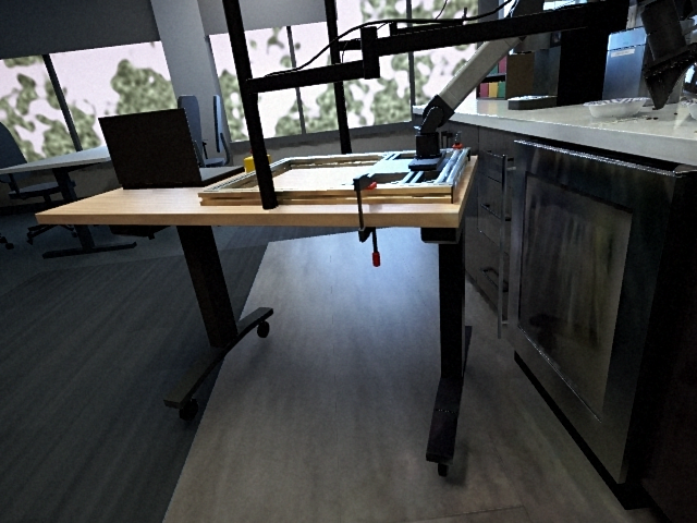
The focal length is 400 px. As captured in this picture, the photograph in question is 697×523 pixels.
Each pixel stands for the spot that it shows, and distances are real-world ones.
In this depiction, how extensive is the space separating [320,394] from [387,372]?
0.267 meters

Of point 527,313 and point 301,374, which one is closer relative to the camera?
point 527,313

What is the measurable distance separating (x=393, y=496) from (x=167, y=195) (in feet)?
3.522

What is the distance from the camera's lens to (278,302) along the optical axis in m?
2.169

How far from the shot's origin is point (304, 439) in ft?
4.187

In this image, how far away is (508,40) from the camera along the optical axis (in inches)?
34.97

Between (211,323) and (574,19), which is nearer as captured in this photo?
(574,19)

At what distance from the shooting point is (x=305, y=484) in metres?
1.128

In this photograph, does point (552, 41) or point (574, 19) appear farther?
point (552, 41)

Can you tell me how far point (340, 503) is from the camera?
106.3 centimetres

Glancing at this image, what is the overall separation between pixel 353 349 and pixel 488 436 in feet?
2.129

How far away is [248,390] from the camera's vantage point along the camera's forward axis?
1525 millimetres

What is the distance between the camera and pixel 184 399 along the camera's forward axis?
133.2 centimetres

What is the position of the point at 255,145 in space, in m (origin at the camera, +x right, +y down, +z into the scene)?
(-0.203, -0.253, 0.879)

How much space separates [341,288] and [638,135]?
162.9cm

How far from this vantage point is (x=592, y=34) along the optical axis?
140.9 cm

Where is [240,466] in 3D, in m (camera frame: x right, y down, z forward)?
(-0.324, 0.615, 1.207)

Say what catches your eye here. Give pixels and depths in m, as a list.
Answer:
- bowl (619,109): 1.013 m
- laptop (174,165): 1.276 m
- dark flat block (538,104): 1.491 m
- appliance door (563,323): 1.081 m
